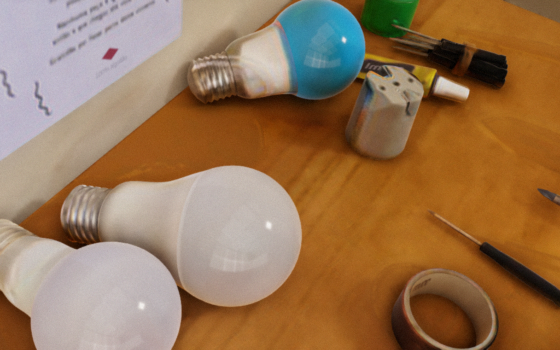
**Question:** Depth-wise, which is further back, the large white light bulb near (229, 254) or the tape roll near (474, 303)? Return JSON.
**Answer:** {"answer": "tape roll"}

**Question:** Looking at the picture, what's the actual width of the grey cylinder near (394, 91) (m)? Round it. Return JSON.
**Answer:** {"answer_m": 0.03}

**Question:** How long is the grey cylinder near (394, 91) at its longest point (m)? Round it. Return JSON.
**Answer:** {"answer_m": 0.05}

